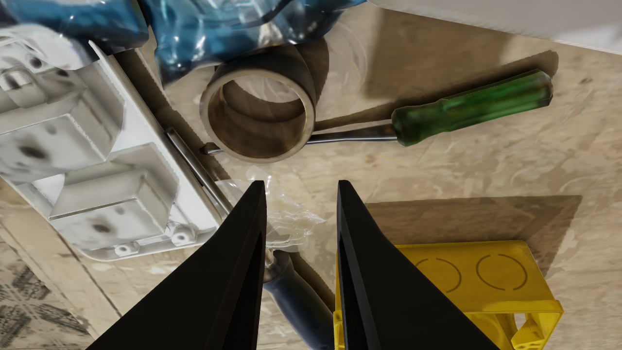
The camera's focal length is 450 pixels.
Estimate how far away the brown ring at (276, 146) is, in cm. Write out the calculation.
Actual size: about 4.4 cm
Edge pixels: (203, 125), (315, 94)
Apparent size = sqrt((315 - 203)^2 + (125 - 94)^2) = 116 px
Depth = focal length * actual size / apparent size = 450 * 4.4 / 116 = 17.1 cm
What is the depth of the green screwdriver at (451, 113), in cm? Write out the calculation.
Actual size: about 7.7 cm
Edge pixels: (354, 141), (552, 84)
Apparent size = sqrt((552 - 354)^2 + (141 - 84)^2) = 206 px
Depth = focal length * actual size / apparent size = 450 * 7.7 / 206 = 16.8 cm
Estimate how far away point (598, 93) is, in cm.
18.4
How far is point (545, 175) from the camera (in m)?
0.213
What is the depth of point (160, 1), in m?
0.143
